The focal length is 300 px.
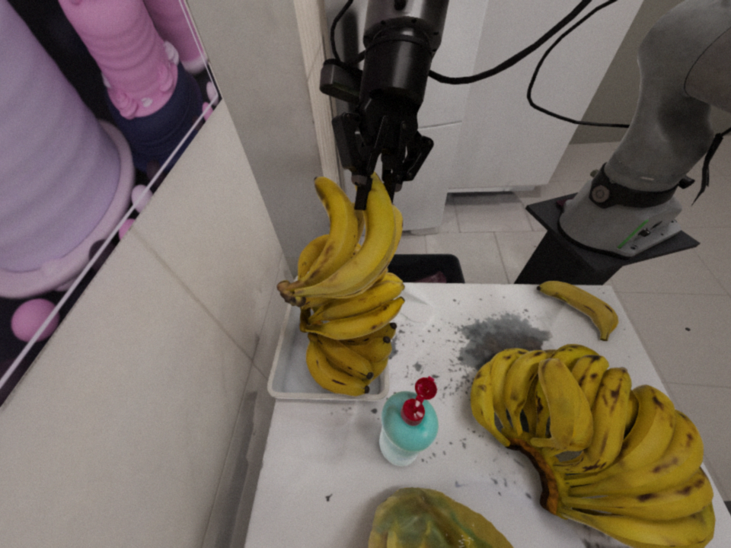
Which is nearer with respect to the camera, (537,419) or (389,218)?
(389,218)

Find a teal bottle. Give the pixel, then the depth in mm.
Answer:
[421,436], 337 mm

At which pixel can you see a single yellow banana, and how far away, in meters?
(604, 321), 0.626 meters

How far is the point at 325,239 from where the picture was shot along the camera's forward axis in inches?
20.99

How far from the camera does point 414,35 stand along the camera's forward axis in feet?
1.056

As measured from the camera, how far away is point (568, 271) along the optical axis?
847mm

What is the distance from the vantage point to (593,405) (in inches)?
17.13

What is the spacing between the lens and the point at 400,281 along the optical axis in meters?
0.561

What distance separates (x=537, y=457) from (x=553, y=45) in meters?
0.657

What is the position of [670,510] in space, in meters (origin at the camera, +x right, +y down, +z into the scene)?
(0.320, 0.255, 0.376)

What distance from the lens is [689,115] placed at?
22.52 inches

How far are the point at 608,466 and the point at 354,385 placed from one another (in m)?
0.321

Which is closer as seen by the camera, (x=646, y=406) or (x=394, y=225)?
(x=394, y=225)

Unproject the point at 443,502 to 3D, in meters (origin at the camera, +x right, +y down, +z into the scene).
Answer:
(0.096, 0.303, 0.413)

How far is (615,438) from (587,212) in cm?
48.0

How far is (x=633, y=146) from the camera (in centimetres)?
60.2

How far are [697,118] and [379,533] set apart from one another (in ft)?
2.612

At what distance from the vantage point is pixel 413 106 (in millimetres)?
366
